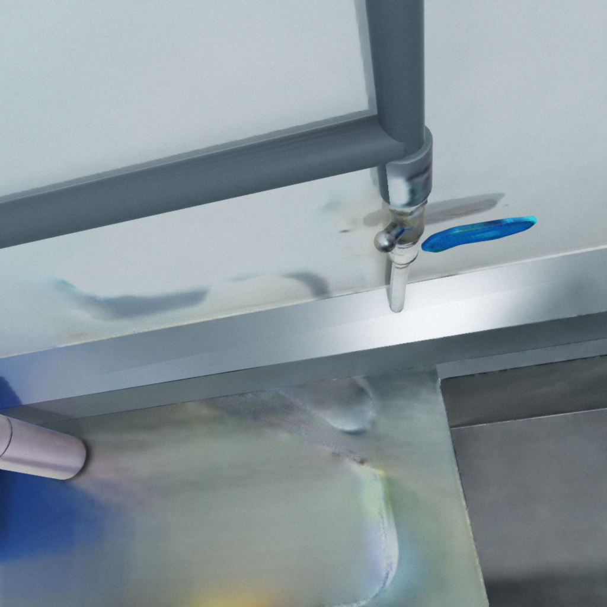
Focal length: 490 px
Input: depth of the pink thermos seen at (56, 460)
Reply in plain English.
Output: The pink thermos seen at (56, 460) is at a depth of 25.9 inches.
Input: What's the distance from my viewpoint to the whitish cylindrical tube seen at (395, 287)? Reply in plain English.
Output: The camera sees the whitish cylindrical tube seen at (395, 287) at a depth of 19.5 inches.
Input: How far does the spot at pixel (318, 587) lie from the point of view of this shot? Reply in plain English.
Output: The camera is separated from the spot at pixel (318, 587) by 22.9 inches.
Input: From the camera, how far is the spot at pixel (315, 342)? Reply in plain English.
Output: Looking through the camera, the spot at pixel (315, 342) is about 22.6 inches away.
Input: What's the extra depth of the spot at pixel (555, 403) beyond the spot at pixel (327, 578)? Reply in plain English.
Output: Along the optical axis, the spot at pixel (555, 403) lies beyond the spot at pixel (327, 578) by 10.3 inches.
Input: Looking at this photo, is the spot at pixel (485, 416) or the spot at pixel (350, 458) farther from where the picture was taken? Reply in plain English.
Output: Ranking the spot at pixel (485, 416) and the spot at pixel (350, 458) by depth, the farther comes out as the spot at pixel (485, 416).
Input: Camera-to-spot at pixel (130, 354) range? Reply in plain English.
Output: The distance between the camera and the spot at pixel (130, 354) comes out to 23.9 inches.
